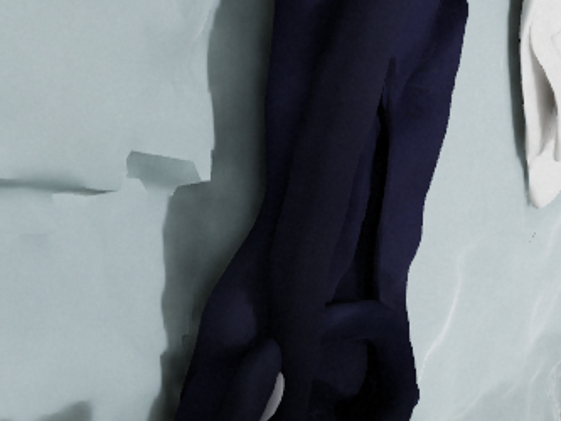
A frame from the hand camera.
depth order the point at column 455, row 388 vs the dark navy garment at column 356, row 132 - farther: point at column 455, row 388
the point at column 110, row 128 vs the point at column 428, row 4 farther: point at column 428, row 4
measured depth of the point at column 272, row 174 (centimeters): 24.7
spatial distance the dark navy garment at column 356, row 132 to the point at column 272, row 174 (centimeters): 3.7
